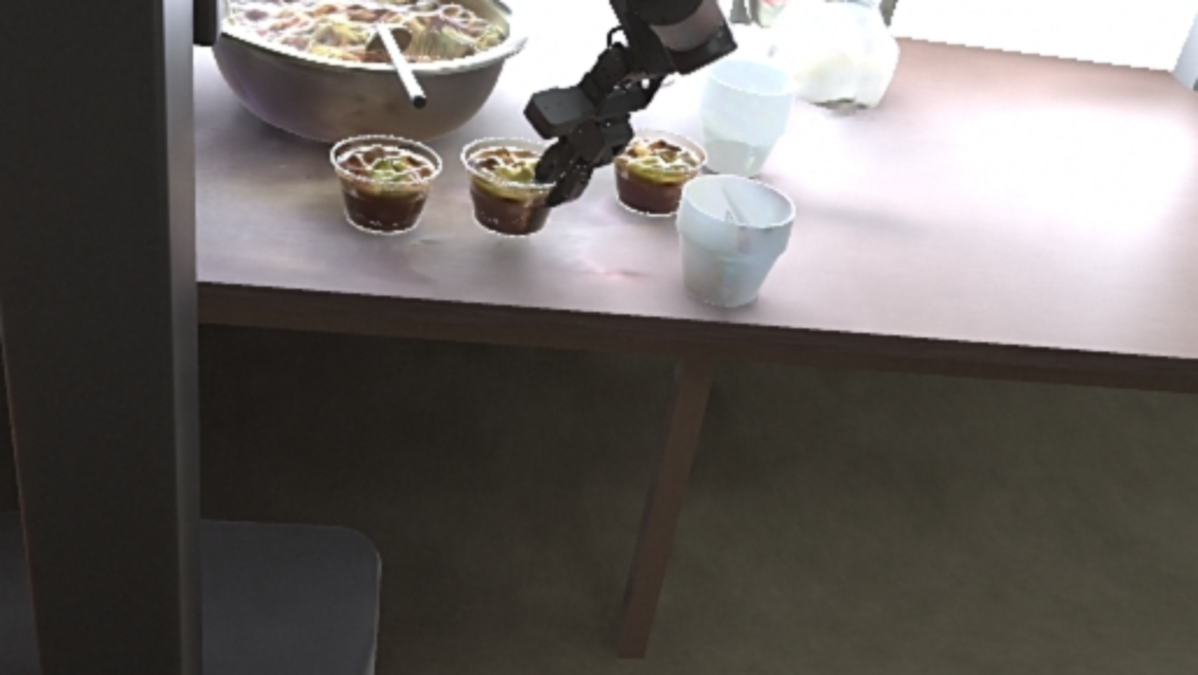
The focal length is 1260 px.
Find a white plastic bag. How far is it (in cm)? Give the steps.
Pixel: (838, 45)
Endpoints: (772, 33), (895, 63)
Size in pixels = √((895 - 772)² + (63 - 33)²) = 127 px
True size ≈ 25.1 cm
Distance = focal length × true size / size in pixels = 1260 × 25.1 / 127 = 249.0 cm
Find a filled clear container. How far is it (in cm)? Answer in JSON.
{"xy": [517, 229], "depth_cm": 164.6}
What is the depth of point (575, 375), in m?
2.801
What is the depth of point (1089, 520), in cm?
266.5
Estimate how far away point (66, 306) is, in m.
1.120
